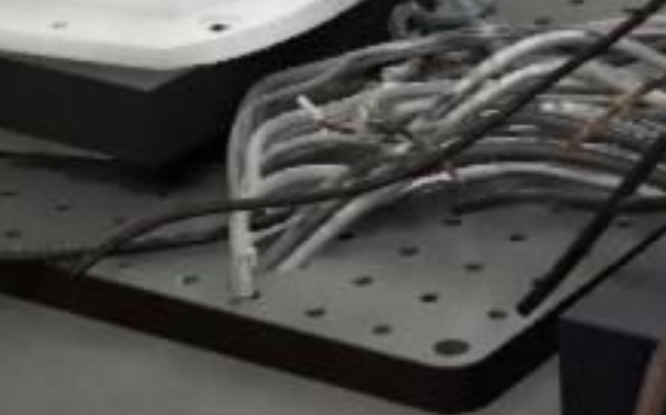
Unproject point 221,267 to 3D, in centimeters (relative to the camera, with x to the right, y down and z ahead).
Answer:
(-3.6, 1.9, 87.7)

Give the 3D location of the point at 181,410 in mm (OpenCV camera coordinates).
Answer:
(-46, 61, 823)

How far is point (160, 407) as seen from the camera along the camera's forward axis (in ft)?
2.708

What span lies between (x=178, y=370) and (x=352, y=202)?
0.279 ft

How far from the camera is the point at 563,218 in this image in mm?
894

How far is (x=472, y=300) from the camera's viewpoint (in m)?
0.842

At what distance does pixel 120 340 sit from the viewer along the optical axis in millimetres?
869

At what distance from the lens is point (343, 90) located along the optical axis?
0.968m

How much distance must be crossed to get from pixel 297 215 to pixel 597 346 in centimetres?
25.9

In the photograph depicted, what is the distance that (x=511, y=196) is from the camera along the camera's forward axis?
71.7 centimetres

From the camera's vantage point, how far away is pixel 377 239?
0.889m

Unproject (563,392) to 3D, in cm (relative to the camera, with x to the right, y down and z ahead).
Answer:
(5.6, 4.5, 66.2)

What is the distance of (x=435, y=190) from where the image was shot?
92.2 centimetres

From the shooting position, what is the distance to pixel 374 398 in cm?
82.2
